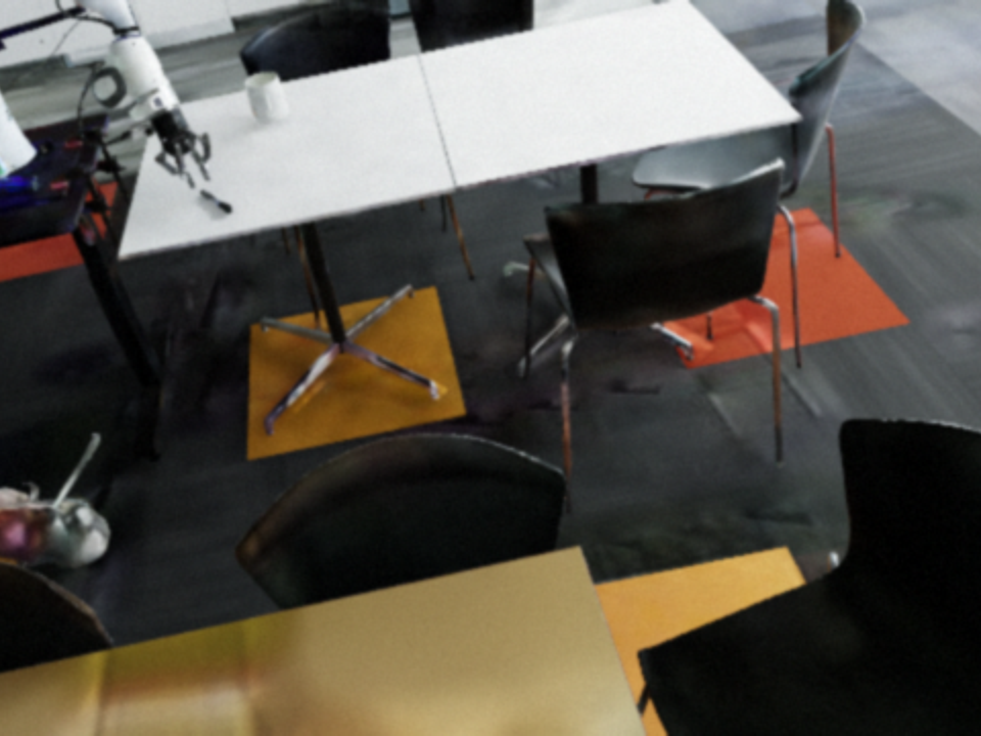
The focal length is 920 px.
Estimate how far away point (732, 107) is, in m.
2.056
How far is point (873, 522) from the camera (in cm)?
135.2
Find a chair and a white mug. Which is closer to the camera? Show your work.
Chair: at (640, 277), depth ~ 183.9 cm
White mug: at (262, 109), depth ~ 236.6 cm
Comparison: 183.9 < 236.6
Closer: chair
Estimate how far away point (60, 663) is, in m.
1.230
